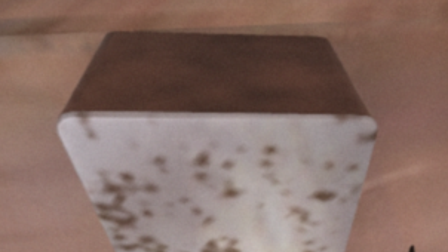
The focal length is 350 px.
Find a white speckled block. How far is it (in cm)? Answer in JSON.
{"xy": [196, 237], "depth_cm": 8.7}
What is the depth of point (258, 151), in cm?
6.9
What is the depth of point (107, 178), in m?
0.072
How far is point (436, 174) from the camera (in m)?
0.129
